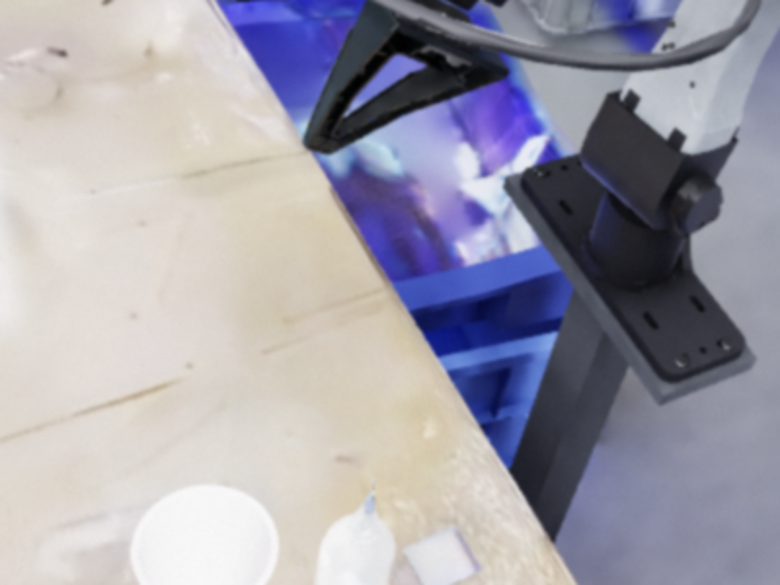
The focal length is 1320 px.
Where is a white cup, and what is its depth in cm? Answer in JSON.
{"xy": [213, 584], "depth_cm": 70.7}
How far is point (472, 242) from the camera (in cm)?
132.8
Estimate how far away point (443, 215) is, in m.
1.346
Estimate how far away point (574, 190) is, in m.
0.959
